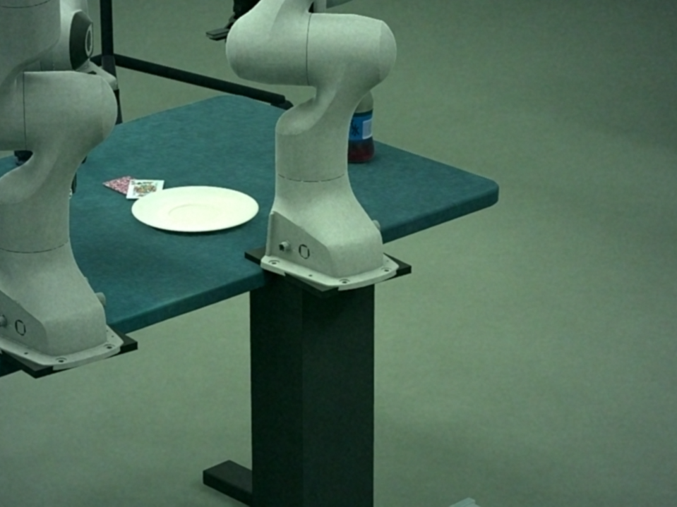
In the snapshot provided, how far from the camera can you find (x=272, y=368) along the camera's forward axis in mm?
4248

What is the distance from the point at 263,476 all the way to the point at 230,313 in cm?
153.6

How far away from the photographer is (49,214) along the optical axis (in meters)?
3.82

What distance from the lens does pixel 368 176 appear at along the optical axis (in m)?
4.56

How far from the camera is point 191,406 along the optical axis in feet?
17.75

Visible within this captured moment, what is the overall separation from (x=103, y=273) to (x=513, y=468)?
4.174 feet

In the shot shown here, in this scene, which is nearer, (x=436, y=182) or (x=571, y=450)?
(x=436, y=182)

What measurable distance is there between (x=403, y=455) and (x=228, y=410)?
1.315 feet

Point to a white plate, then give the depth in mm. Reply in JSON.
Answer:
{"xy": [181, 206], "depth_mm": 4407}

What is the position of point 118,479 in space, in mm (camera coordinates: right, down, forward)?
(-414, 427, 5106)

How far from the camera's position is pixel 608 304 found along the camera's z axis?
232.42 inches

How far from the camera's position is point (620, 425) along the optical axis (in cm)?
532.8

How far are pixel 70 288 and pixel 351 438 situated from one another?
64.6 centimetres

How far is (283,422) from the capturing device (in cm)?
425.8

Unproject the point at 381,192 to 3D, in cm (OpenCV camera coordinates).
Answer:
(7.1, -10.2, 448.6)

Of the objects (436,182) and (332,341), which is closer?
(332,341)

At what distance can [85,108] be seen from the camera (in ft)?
12.36

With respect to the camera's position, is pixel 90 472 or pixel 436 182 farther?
pixel 90 472
